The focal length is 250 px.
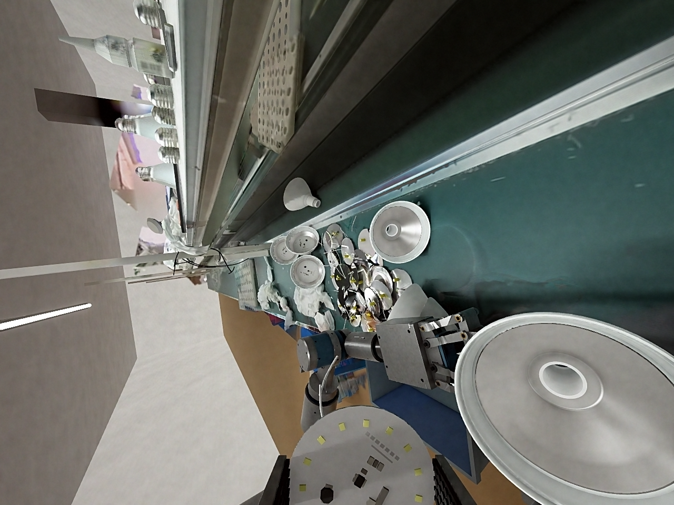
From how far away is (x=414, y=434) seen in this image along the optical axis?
0.14 m

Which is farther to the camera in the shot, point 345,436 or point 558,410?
point 558,410

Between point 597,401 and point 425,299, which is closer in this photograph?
point 597,401

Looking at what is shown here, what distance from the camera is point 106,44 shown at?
0.20 m

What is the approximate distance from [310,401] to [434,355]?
310 millimetres

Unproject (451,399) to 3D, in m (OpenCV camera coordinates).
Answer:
(0.615, 0.790, 1.357)

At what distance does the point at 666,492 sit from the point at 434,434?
4.435 feet

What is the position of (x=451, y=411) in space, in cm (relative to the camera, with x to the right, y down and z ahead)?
(60.8, 84.6, 134.4)

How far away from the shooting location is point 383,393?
1.57 metres

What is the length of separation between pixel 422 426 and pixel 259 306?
117.6 centimetres

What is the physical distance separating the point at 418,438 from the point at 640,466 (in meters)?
0.13

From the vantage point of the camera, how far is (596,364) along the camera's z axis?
0.17m

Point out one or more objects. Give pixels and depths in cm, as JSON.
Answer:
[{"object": "small glue bottle", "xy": [144, 57], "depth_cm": 21.2}, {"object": "crumpled white wad", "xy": [269, 291], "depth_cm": 131.6}, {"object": "white empty housing", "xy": [403, 224], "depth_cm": 52.3}]

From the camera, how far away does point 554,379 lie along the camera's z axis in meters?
0.20

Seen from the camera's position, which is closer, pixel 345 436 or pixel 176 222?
pixel 345 436

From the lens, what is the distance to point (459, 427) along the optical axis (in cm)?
123.4

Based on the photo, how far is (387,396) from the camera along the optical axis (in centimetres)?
155.0

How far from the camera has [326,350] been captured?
45.7 cm
